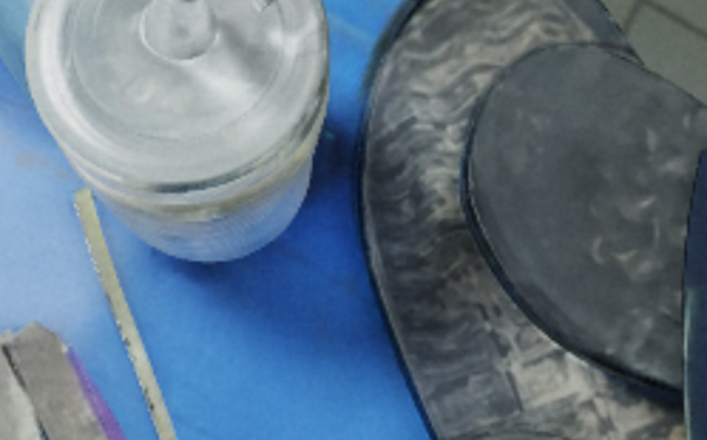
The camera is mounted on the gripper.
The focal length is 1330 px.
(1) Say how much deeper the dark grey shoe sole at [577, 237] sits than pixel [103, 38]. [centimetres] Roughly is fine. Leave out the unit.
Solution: 15
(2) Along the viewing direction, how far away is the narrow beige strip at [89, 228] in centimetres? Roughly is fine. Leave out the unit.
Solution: 41
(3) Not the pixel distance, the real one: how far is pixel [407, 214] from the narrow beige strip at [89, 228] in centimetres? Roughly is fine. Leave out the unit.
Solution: 10
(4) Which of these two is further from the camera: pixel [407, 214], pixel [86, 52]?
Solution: pixel [407, 214]
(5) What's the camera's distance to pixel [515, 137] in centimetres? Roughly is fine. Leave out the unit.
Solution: 41
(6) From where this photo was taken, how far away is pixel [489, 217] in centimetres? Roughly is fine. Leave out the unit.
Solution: 40
